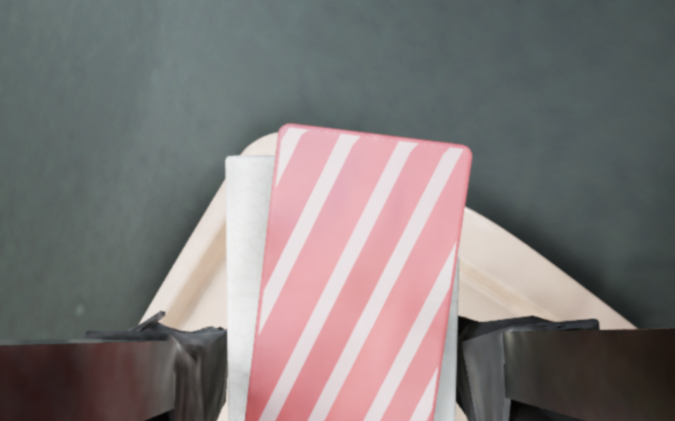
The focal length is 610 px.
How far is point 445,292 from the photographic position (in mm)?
82

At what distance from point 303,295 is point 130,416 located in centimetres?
2.6

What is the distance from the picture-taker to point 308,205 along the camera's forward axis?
0.081 metres

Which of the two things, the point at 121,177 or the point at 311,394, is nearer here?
the point at 311,394

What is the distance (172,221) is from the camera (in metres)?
0.200

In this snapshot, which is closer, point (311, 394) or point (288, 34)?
point (311, 394)

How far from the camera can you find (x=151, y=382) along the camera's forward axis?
0.074 meters

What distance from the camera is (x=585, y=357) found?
65 mm

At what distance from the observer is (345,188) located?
8.1 cm

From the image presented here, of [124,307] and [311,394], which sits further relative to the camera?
[124,307]

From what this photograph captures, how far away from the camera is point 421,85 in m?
0.194

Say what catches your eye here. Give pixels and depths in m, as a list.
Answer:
- striped block (384,225): 0.081 m

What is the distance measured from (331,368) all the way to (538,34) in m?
0.147

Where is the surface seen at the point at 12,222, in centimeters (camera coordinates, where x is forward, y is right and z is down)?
(20.1, -10.8, 0.4)

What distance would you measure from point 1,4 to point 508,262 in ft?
0.588

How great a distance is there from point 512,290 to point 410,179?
4.71 inches

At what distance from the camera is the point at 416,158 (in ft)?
0.265

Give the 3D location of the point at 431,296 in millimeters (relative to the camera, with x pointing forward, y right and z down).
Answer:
(82, 13, 11)
